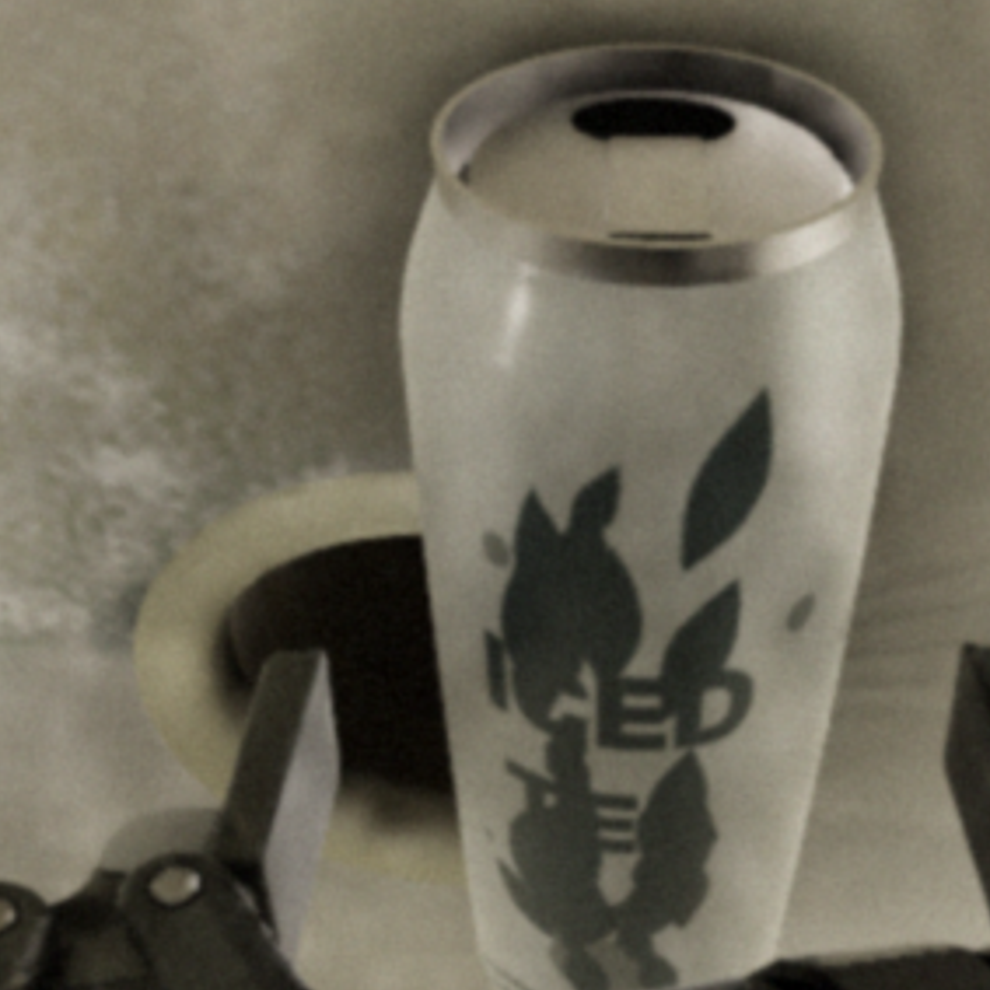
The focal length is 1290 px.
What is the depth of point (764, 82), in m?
0.133
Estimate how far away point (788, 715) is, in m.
0.139
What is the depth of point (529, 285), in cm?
10.8
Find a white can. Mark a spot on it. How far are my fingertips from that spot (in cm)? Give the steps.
Where the fingertips would meet: at (642, 661), depth ≈ 16.8 cm
White can: at (606, 204), depth ≈ 11.2 cm
Forward = object depth - fingertip depth = 11.2 - 16.8 = -5.6 cm
Right of the fingertips ≈ -0.5 cm
Down from the fingertips ≈ -5.4 cm
Total distance = √(forward² + right² + down²) = √((-5.6)² + (-0.5)² + (-5.4)²) = 7.8 cm
